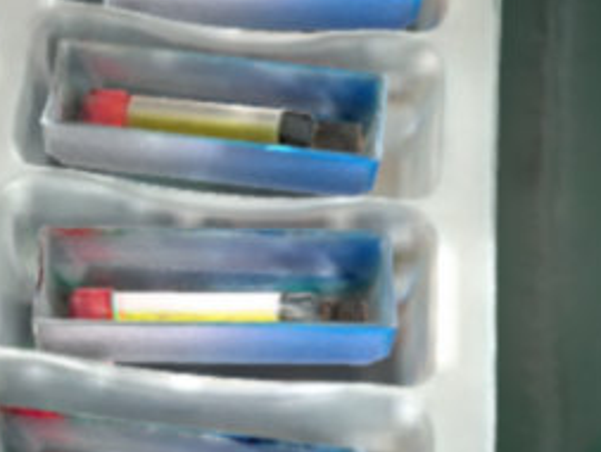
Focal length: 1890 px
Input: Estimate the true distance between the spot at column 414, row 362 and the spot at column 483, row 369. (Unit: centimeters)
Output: 2 centimetres.
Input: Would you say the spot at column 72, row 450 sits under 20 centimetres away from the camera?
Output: No.
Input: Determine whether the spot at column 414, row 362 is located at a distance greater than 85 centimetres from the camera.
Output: No.
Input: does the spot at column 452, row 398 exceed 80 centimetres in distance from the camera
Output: No.
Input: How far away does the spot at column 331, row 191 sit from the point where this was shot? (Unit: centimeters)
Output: 45 centimetres.
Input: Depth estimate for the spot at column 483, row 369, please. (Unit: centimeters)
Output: 41 centimetres.
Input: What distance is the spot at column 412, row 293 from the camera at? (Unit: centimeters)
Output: 44 centimetres.
